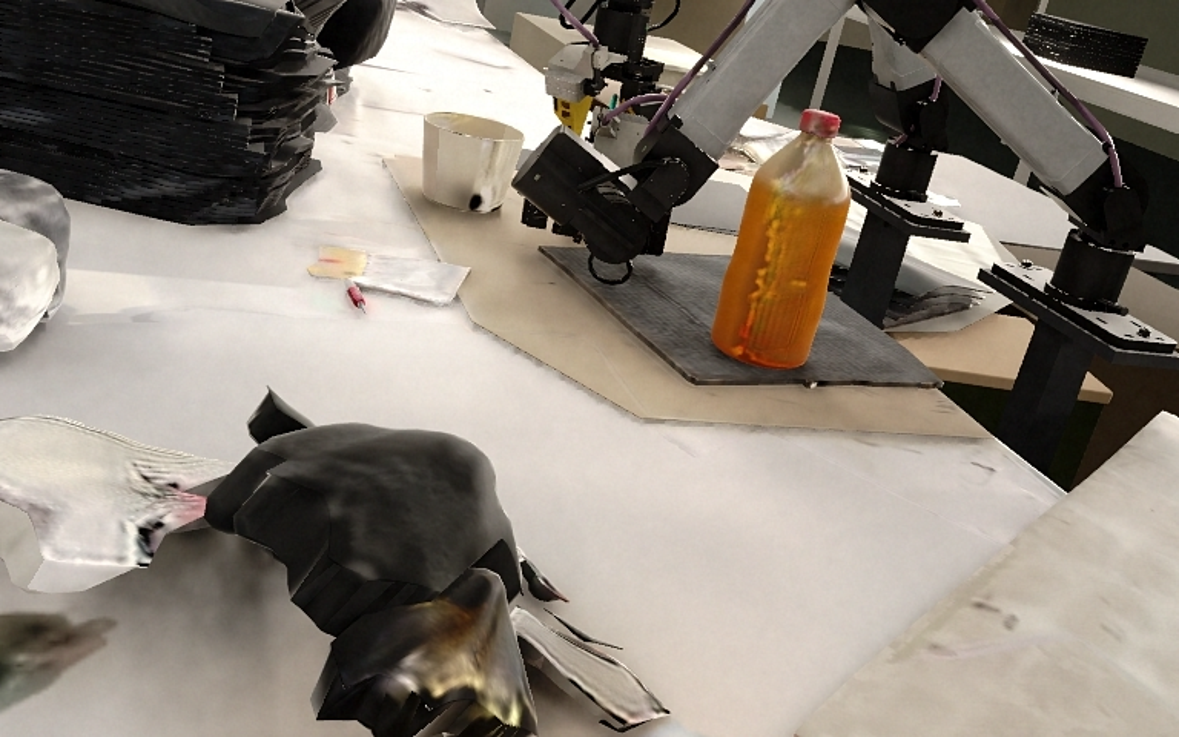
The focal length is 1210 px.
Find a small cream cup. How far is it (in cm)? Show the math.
Pixel: (485, 161)
Endpoints: (422, 155), (514, 170)
Apparent size = √((514 - 422)² + (170 - 155)²) = 93 px
Physical size ≈ 10.1 cm
Distance = focal length × physical size / apparent size = 1210 × 10.1 / 93 = 131.4 cm
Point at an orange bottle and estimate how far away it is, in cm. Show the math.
Pixel: (786, 277)
Endpoints: (754, 365), (814, 135)
Apparent size = √((814 - 754)² + (365 - 135)²) = 238 px
Physical size ≈ 20.0 cm
Distance = focal length × physical size / apparent size = 1210 × 20.0 / 238 = 101.7 cm
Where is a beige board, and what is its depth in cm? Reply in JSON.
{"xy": [502, 280], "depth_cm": 114.5}
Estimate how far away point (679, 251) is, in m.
1.368
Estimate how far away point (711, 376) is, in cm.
101.2
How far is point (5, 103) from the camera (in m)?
1.097
